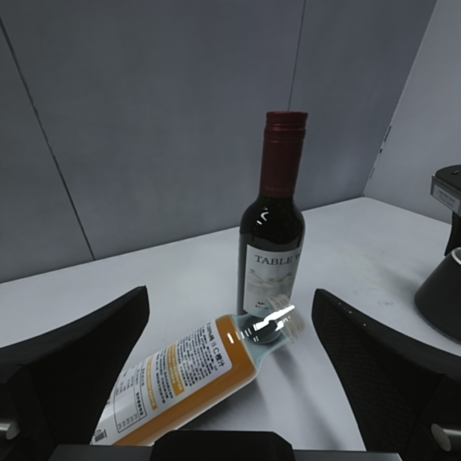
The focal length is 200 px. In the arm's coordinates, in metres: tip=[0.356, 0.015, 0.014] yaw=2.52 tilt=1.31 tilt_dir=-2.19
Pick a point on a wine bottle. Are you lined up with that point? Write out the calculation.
Wine bottle: pixel (263, 258)
Where the gripper would land if lowered straight down: (228, 345)
Offset right in the image ≈ 0.027 m
Offset up in the image ≈ 0.053 m
Image right, in the arm's axes = (cos(yaw), sin(yaw)) = (cos(2.52), sin(2.52)) = (-0.813, 0.582)
Image up, in the arm's axes = (-sin(yaw), cos(yaw)) = (-0.582, -0.813)
Move = offset right × image right + offset up × image up = 0.027 × (-0.813, 0.582) + 0.053 × (-0.582, -0.813) = (-0.053, -0.027) m
Goal = tip + move = (0.356, 0.015) + (-0.053, -0.027) = (0.303, -0.012) m
Length of the move = √((-0.053)² + (-0.027)²) = 0.059 m
Lined up (within 0.02 m)? 0.059 ≥ 0.02, so no
